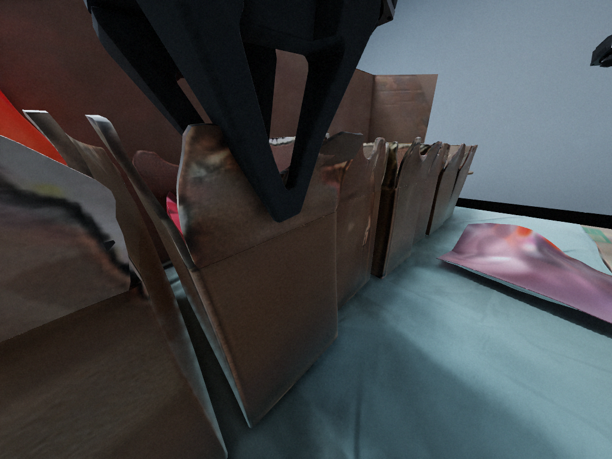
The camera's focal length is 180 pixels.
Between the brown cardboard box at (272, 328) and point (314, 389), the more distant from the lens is point (314, 389).
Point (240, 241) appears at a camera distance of 85 millimetres.
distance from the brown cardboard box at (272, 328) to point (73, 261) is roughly 96 millimetres
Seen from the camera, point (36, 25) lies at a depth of 194 millimetres.
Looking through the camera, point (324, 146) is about 92 millimetres away.
